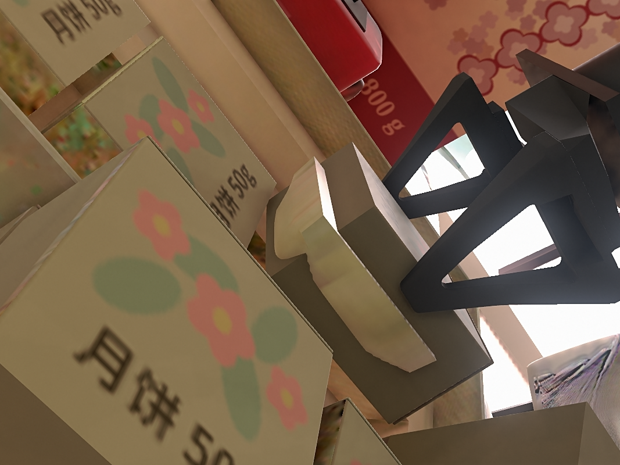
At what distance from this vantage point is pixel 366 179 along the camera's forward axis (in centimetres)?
30.4

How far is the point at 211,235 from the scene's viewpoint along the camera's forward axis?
0.663 feet

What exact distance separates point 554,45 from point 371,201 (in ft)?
1.289

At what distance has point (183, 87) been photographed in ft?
1.090

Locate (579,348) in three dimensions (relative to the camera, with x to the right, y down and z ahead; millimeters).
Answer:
(573, 246, 1567)

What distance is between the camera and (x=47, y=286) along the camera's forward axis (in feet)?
0.476

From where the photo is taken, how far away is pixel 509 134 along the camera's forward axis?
360mm

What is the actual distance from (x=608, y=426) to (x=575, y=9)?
1087 millimetres

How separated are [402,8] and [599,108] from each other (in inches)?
14.03

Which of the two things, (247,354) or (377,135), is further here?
(377,135)

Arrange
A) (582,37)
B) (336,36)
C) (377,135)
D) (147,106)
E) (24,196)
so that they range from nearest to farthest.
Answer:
(24,196), (147,106), (336,36), (582,37), (377,135)

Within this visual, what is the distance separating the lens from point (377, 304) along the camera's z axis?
28.6 centimetres

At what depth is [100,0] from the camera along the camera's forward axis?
12.08 inches

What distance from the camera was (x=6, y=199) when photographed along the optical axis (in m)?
0.238

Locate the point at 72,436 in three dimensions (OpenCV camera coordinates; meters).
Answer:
(-0.043, 0.037, 0.135)

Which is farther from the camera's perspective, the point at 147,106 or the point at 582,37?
the point at 582,37

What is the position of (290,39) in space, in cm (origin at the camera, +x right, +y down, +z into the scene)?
(-1.3, -12.3, 47.7)

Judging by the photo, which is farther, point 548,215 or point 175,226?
point 548,215

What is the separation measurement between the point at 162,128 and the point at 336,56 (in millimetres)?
275

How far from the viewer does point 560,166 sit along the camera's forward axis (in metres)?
0.248

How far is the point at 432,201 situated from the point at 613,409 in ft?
4.185

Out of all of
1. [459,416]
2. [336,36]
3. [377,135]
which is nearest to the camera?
[459,416]

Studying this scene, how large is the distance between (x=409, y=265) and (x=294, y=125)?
0.229 m
